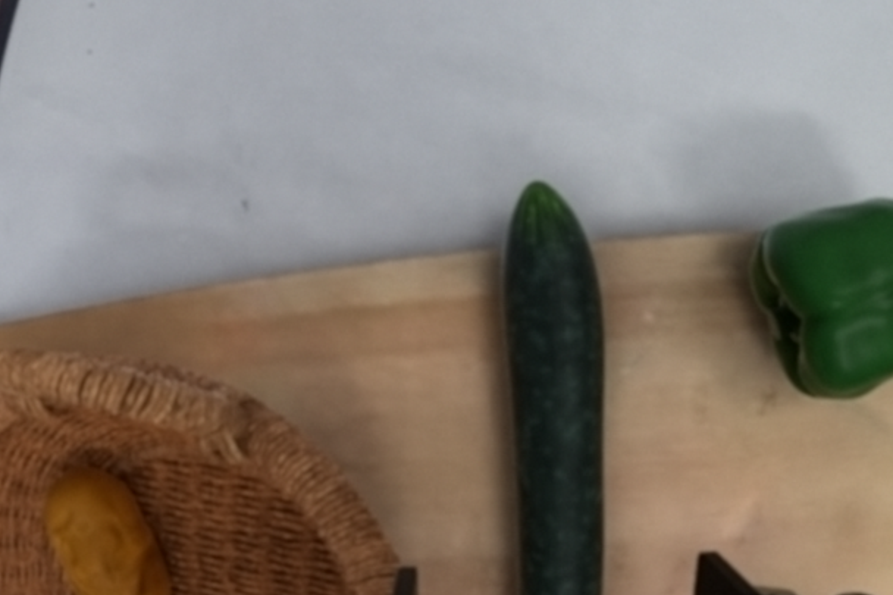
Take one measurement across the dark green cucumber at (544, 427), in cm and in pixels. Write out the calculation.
True size ~ 3.7 cm
Endpoints: (511, 429), (603, 425)
Apparent size = sqrt((603 - 511)**2 + (429 - 425)**2) = 92 px
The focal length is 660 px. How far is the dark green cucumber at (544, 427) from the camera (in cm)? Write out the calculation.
Depth = focal length * true size / apparent size = 660 * 3.7 / 92 = 26.5 cm
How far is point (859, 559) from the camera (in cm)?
27.8
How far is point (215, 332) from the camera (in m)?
0.308
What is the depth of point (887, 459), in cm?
27.0
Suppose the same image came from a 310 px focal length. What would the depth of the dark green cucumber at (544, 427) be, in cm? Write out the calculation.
Depth = focal length * true size / apparent size = 310 * 3.7 / 92 = 12.5 cm
